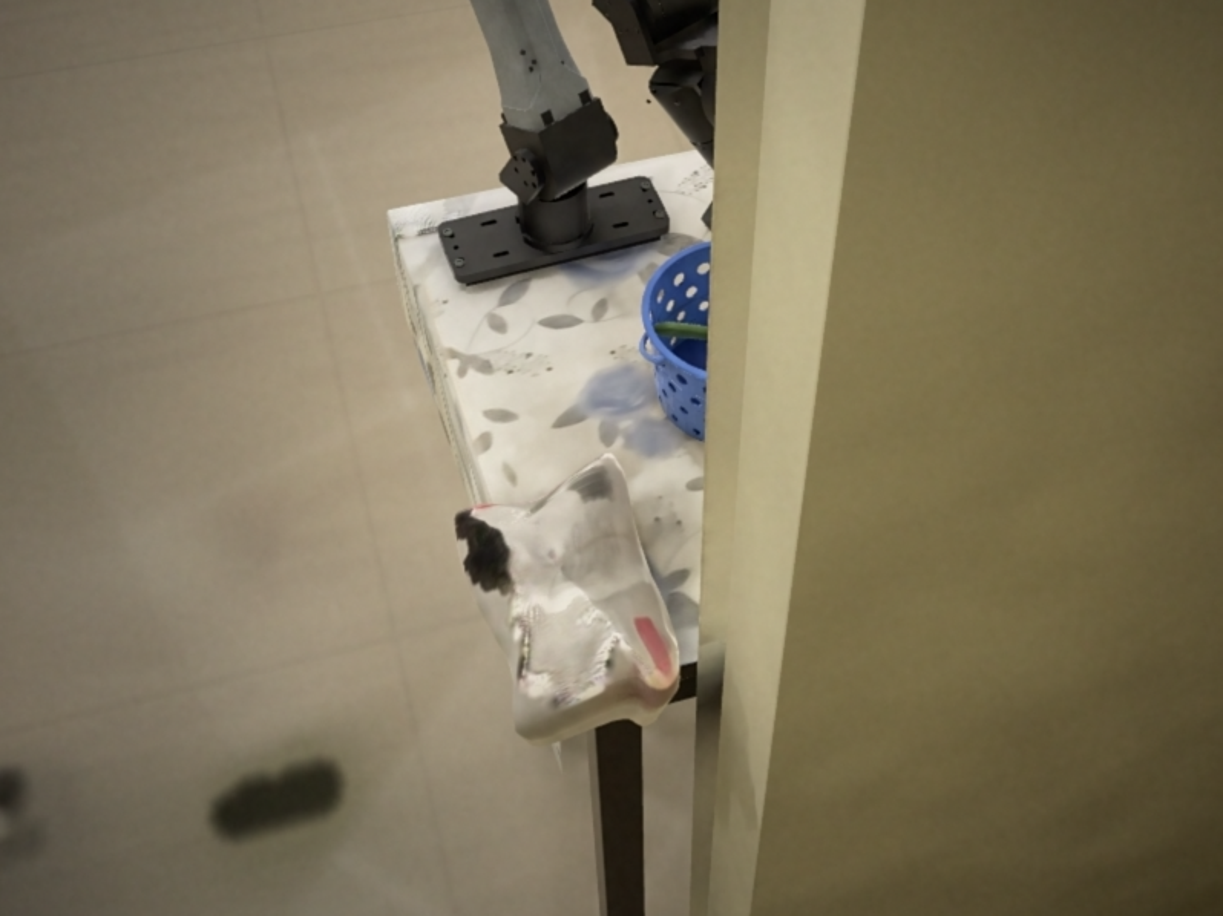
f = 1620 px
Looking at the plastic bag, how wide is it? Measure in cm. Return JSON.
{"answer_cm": 12.2}
